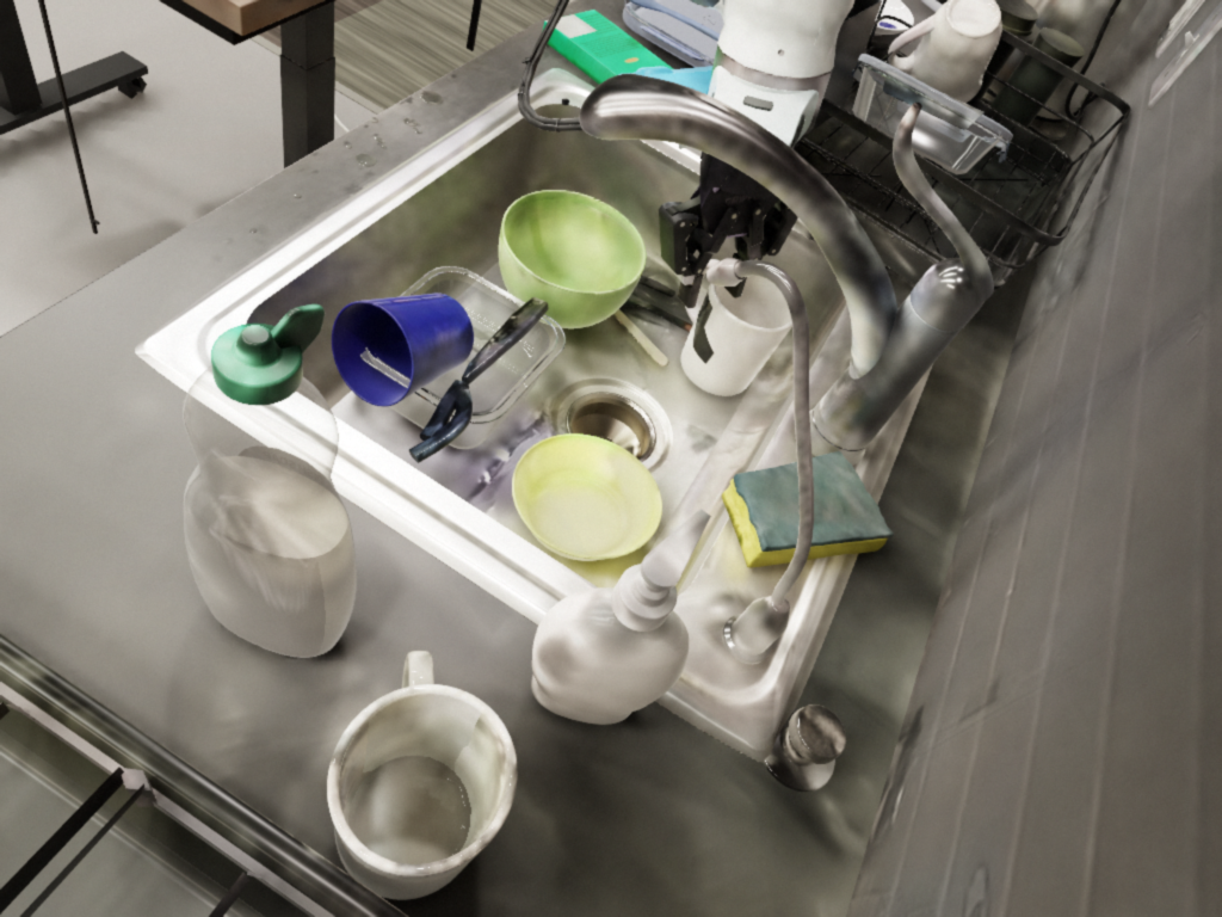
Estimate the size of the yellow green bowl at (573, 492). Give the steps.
Real span ≈ 12.5 cm
Opposite edges: (513, 497), (660, 497)
Span in pixels = 660 - 513 = 147 px
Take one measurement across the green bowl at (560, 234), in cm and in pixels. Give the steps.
Real span ≈ 14.5 cm
Opposite edges: (504, 212), (629, 296)
Span in pixels = sqrt((629 - 504)^2 + (296 - 212)^2) = 151 px
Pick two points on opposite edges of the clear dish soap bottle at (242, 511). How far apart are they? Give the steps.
Real span ≈ 7.1 cm
Opposite edges: (183, 512), (345, 510)
Span in pixels = sqrt((345 - 183)^2 + (512 - 510)^2) = 162 px
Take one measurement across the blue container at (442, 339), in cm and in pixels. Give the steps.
Real span ≈ 11.1 cm
Opposite edges: (334, 357), (473, 343)
Span in pixels = sqrt((473 - 334)^2 + (357 - 343)^2) = 140 px
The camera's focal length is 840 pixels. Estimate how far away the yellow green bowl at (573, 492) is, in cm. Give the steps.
Distance = focal length * real span / span in pixels = 840 * 12.5 / 147 = 71.4 cm
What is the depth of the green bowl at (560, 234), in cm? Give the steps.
Distance = focal length * real span / span in pixels = 840 * 14.5 / 151 = 80.7 cm
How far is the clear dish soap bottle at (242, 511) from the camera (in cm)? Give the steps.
Distance = focal length * real span / span in pixels = 840 * 7.1 / 162 = 36.8 cm
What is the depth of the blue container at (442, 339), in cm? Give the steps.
Distance = focal length * real span / span in pixels = 840 * 11.1 / 140 = 66.6 cm
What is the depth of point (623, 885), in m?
0.445
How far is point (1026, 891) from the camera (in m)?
0.339
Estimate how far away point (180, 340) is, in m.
0.560
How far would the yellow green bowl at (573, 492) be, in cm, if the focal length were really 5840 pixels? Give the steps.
Distance = focal length * real span / span in pixels = 5840 * 12.5 / 147 = 496.6 cm
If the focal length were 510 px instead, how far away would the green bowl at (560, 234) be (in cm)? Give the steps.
Distance = focal length * real span / span in pixels = 510 * 14.5 / 151 = 49.0 cm
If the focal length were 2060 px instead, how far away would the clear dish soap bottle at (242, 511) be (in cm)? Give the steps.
Distance = focal length * real span / span in pixels = 2060 * 7.1 / 162 = 90.3 cm
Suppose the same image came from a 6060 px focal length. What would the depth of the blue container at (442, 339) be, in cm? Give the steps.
Distance = focal length * real span / span in pixels = 6060 * 11.1 / 140 = 480.5 cm
